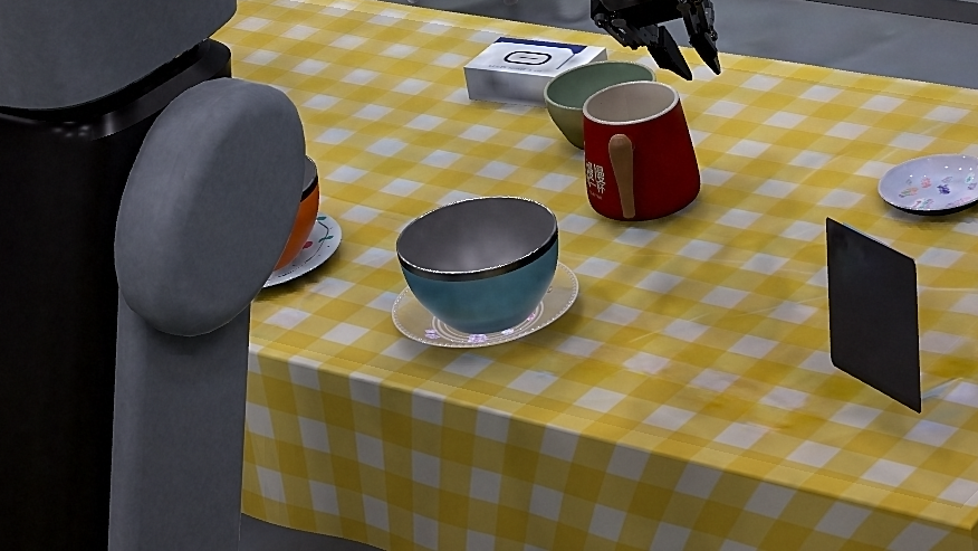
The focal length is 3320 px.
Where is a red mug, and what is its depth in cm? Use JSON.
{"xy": [623, 174], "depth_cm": 256.9}
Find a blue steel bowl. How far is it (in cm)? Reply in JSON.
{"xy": [449, 254], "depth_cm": 254.8}
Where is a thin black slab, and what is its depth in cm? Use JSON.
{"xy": [888, 361], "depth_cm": 224.5}
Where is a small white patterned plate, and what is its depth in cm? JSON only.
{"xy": [939, 174], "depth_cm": 261.2}
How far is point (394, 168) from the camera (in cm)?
278.6
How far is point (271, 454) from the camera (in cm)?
256.1
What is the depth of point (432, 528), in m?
2.478
